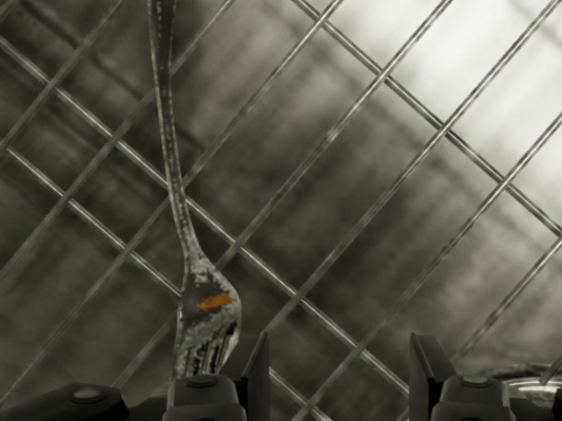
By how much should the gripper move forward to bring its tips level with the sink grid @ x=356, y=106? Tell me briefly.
5.7 cm along the approach axis.

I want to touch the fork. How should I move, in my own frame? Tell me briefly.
The fingertips need to go 3.9 cm to the left, 0.4 cm up and 4.8 cm forward.

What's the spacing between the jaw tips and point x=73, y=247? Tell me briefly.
It measures 13.1 cm.

